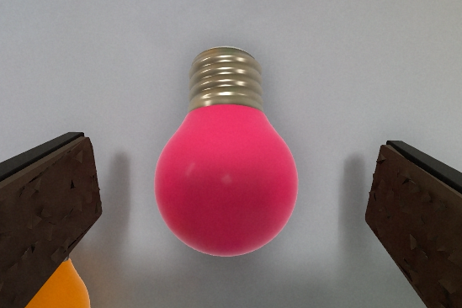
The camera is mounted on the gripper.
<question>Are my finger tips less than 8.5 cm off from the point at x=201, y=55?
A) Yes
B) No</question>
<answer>A)</answer>
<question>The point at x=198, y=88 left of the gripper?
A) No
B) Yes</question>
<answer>B)</answer>
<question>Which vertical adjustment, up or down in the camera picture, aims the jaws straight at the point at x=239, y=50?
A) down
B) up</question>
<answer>B)</answer>
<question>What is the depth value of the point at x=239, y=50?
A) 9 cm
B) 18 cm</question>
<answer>A)</answer>
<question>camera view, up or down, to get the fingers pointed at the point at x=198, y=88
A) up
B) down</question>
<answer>A)</answer>
